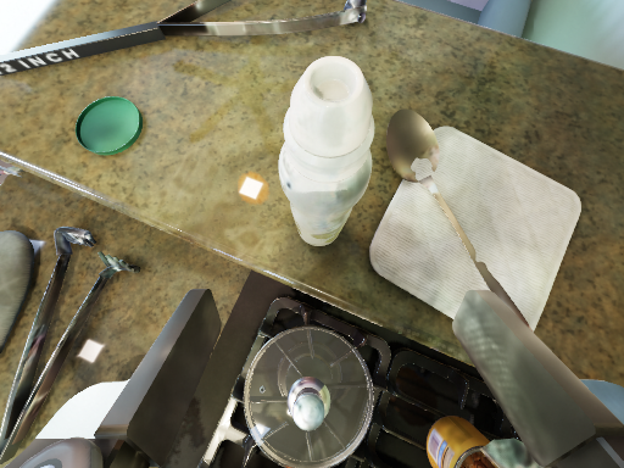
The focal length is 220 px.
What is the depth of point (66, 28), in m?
0.333
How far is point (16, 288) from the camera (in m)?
0.395
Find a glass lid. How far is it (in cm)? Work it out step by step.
Position in the image: (330, 397)
Opposite edges: (243, 396), (374, 396)
Size in the image = 374 - 243 = 131 px
True size ≈ 19.1 cm
Depth = focal length · true size / size in the image = 220 · 19.1 / 131 = 32.1 cm
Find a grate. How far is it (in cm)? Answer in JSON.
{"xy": [464, 382], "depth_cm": 33.6}
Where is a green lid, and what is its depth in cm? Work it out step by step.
Position in the image: (93, 127)
Opposite edges: (75, 125), (142, 125)
Size in the image = 142 - 75 = 67 px
True size ≈ 9.3 cm
Depth = focal length · true size / size in the image = 220 · 9.3 / 67 = 30.5 cm
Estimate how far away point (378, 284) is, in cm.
25.5
